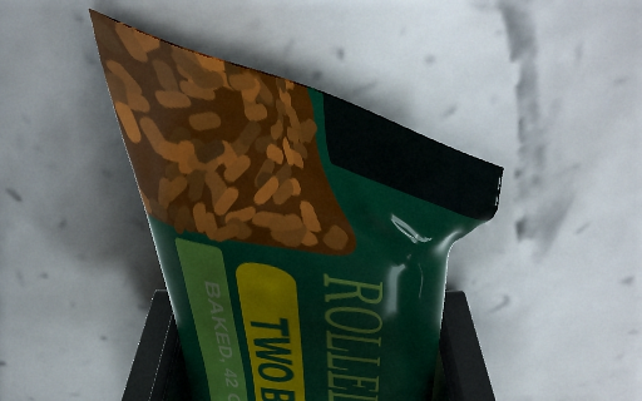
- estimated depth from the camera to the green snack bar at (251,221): 83 mm
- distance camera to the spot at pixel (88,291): 121 mm
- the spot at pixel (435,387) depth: 109 mm
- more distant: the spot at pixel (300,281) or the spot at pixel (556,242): The spot at pixel (556,242)
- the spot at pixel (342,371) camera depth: 100 mm
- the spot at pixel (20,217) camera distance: 110 mm
